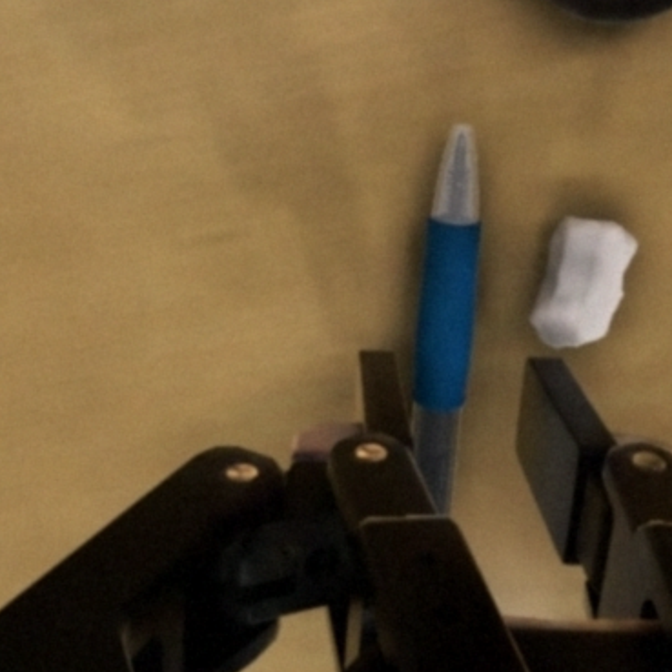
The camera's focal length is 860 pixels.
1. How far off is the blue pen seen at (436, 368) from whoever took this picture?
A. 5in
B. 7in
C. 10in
B
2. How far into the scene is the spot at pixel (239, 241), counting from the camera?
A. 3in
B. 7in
B
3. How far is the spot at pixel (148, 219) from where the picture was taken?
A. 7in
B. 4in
A
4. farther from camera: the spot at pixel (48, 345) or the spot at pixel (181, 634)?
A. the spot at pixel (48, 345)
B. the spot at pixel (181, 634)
A
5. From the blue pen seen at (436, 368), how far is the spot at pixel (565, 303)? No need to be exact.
1in
